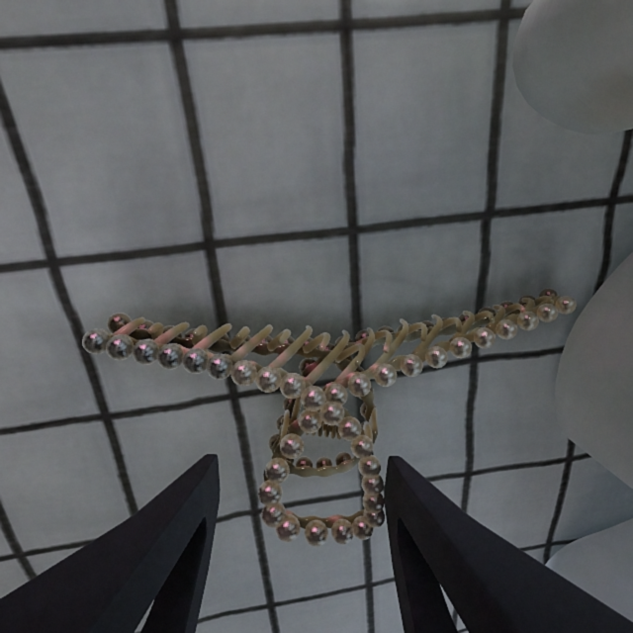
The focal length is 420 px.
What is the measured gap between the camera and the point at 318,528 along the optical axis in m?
0.094

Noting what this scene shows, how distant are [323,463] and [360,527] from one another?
1.22 inches

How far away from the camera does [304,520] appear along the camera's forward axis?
9.7 cm

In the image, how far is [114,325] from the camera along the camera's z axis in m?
0.101

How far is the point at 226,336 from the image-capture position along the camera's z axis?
0.113m

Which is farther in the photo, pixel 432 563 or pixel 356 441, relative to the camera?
pixel 356 441

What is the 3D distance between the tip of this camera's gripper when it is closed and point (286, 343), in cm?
3.5

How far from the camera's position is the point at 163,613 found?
0.083m

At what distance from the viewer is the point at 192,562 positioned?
0.089 meters

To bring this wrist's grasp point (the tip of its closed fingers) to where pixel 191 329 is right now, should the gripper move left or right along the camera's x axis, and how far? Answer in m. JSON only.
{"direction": "left", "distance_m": 0.030}

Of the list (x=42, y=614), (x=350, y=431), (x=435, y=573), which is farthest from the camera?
(x=350, y=431)

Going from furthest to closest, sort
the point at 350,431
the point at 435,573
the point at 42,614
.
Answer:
1. the point at 350,431
2. the point at 435,573
3. the point at 42,614

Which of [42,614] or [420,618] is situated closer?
[42,614]

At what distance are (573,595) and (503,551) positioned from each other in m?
0.011

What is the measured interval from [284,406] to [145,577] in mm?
65

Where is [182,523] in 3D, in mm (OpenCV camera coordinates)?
(-25, 38, 77)

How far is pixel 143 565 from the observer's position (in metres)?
0.060

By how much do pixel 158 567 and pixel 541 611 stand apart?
55 mm

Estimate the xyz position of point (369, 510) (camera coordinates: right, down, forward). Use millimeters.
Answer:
(12, 45, 97)

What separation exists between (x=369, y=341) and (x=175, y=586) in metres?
0.068

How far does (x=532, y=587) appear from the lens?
55mm

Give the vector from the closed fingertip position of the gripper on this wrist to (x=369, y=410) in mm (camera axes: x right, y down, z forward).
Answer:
(20, -13, 17)

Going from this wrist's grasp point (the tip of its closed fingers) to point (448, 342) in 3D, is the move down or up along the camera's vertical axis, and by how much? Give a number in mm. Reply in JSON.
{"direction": "up", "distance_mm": 35}

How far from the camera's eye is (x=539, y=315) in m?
0.113

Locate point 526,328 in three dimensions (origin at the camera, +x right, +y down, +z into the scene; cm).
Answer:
(5.6, 0.3, 11.0)

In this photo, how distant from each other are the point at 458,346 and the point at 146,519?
0.076 m

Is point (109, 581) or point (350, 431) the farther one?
point (350, 431)
